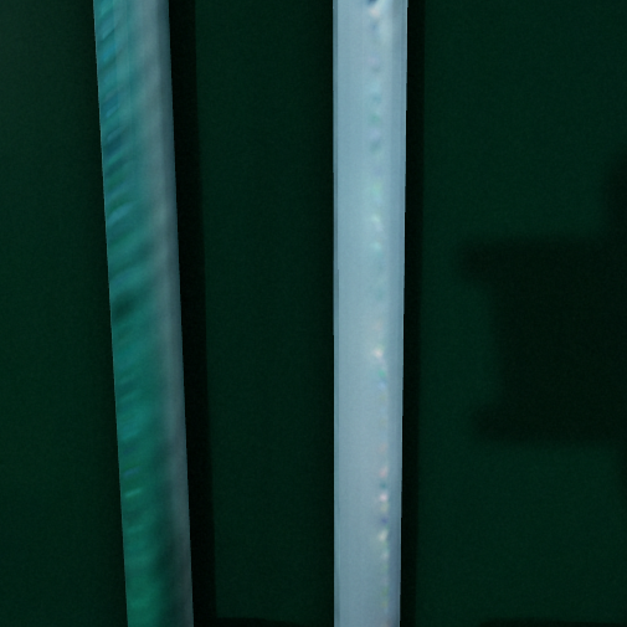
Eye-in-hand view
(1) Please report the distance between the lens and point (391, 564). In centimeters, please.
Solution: 9.1 cm
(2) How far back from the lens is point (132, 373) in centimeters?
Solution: 8.7 cm
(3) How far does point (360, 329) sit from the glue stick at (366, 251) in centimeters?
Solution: 0.8 cm
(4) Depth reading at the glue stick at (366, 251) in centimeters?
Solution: 8.5 cm
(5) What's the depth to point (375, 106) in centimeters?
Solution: 8.2 cm
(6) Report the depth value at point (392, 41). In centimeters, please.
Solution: 8.2 cm
